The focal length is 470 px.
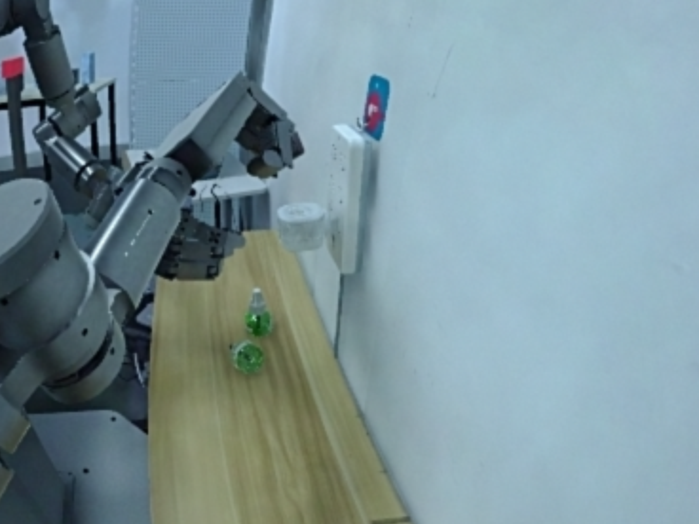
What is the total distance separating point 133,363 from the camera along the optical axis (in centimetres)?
162.4

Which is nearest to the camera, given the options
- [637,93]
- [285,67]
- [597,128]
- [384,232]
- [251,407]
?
[637,93]

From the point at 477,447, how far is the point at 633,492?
0.17m

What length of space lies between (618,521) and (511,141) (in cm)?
25.6

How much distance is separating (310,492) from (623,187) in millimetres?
487

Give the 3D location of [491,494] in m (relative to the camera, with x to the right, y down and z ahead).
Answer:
(0.109, 0.192, 0.338)

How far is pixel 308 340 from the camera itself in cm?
78.0

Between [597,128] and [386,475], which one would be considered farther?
[386,475]

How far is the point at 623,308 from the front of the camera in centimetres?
21.2

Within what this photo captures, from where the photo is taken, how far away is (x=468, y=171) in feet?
1.17

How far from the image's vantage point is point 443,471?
417 mm

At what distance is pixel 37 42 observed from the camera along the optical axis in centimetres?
66.7

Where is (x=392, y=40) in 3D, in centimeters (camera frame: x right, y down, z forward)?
(4.1, -25.4, 49.7)

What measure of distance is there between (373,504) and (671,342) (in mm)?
436

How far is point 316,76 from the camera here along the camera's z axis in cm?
84.9

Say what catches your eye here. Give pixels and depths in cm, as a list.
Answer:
- white power strip [342, 249]: 58.9 cm
- white mosquito repellent heater [306, 228]: 56.3 cm
- thin rounded square plate [375, 90]: 54.8 cm

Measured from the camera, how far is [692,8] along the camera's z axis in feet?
0.50
